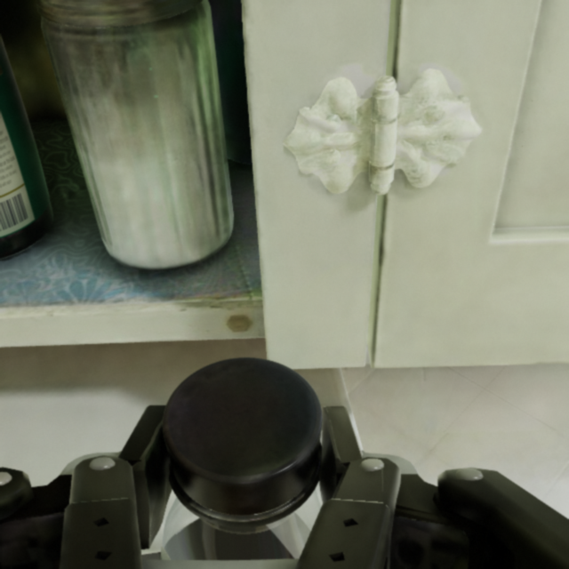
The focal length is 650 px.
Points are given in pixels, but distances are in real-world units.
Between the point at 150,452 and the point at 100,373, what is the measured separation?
0.273 m

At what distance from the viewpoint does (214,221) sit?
0.319m

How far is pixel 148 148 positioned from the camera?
27.7 centimetres

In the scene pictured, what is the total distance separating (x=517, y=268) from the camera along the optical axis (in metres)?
0.263

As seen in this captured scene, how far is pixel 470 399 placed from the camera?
2.347ft

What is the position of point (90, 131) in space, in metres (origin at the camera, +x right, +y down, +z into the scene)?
(-0.082, -0.065, 0.275)

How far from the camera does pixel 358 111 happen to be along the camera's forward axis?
0.714ft

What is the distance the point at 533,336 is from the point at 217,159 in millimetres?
164

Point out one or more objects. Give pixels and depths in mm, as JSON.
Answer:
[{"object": "ribbed container", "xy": [135, 92], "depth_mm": 260}]

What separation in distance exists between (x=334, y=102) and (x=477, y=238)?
81 mm

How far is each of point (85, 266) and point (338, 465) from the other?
22.5 centimetres

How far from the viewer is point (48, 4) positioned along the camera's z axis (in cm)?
24.6

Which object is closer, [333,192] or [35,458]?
[333,192]

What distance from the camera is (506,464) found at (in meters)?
0.651

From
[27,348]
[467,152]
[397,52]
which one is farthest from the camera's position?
[27,348]

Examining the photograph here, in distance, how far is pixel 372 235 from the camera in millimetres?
252

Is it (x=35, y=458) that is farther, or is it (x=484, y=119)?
(x=35, y=458)

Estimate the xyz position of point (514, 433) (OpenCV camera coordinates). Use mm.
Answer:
(239, 155, 680)
